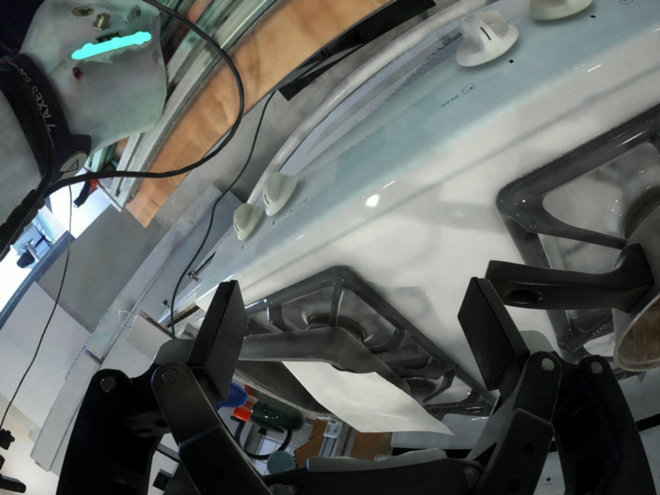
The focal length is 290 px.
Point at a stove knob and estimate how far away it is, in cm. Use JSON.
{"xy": [244, 223], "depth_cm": 35.5}
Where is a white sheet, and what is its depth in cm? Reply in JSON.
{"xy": [329, 386], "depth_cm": 30.9}
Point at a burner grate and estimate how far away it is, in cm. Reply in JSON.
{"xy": [311, 286], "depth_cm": 29.2}
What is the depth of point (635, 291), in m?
0.094
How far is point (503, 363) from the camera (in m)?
0.073
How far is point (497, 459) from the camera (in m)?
0.040
